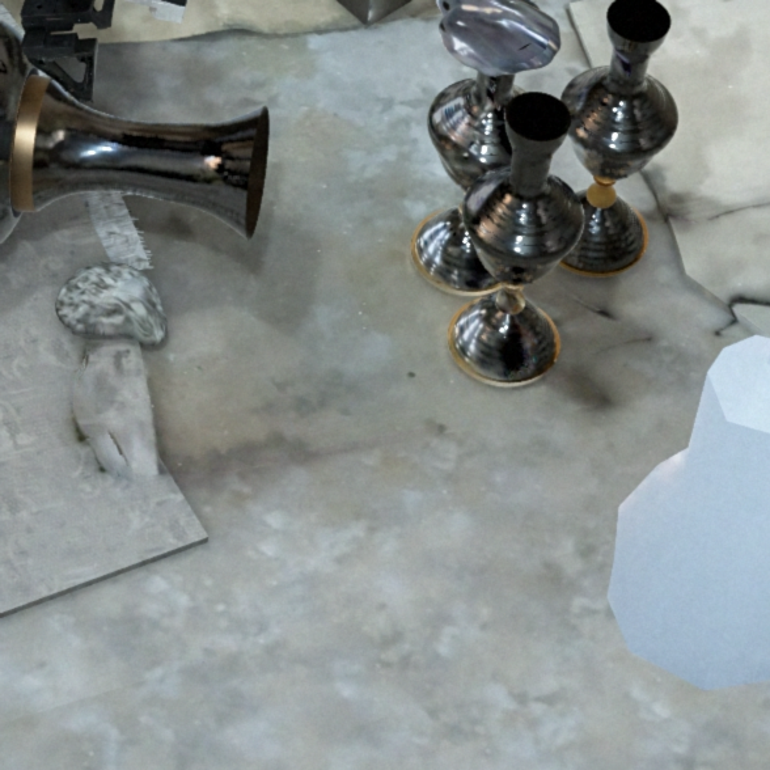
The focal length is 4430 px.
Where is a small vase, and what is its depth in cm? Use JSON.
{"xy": [525, 212], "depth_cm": 396.0}
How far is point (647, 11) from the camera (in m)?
4.017
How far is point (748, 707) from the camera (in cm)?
393.7
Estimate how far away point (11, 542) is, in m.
3.914
